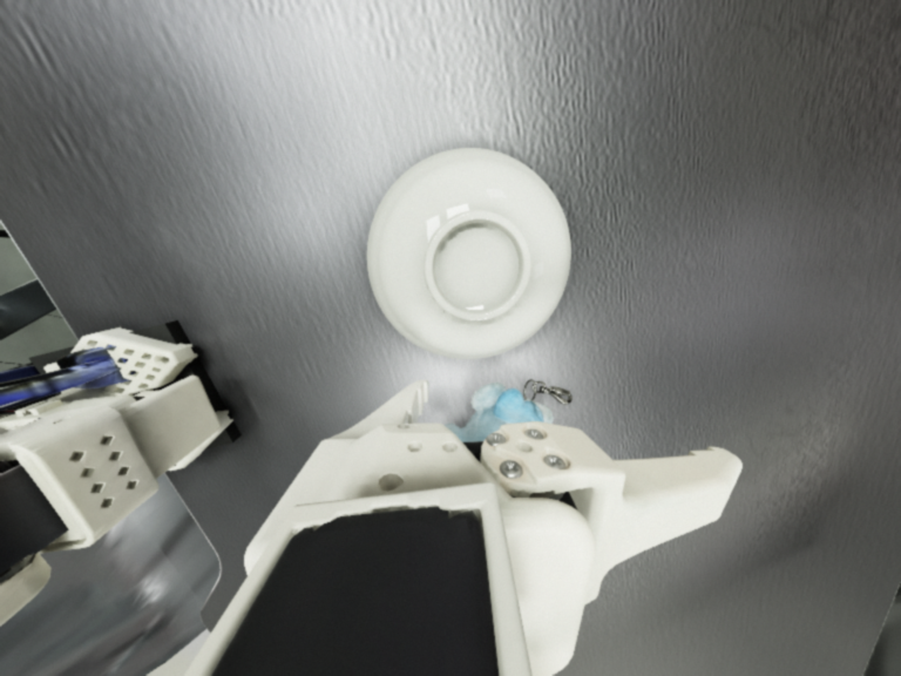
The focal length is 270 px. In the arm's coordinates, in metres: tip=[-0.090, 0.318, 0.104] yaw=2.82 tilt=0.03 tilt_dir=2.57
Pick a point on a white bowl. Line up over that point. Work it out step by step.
White bowl: at (481, 290)
Going straight down, the gripper lands at: (455, 357)
Gap right in the image: about 0.011 m
Gap up in the image: about 0.049 m
Image right, in the arm's axes = (cos(yaw), sin(yaw)) = (cos(2.82), sin(2.82)) = (-0.949, 0.316)
Image up, in the arm's axes = (-sin(yaw), cos(yaw)) = (-0.316, -0.949)
Move = gap right * image right + gap up * image up = 0.011 * (-0.949, 0.316) + 0.049 * (-0.316, -0.949) = (-0.026, -0.043) m
New position = tip + move = (-0.090, 0.318) + (-0.026, -0.043) = (-0.116, 0.275) m
Distance to move = sqrt((-0.026)^2 + (-0.043)^2) = 0.050 m
Already lined up (within 0.02 m)? 0.050 >= 0.02, so no
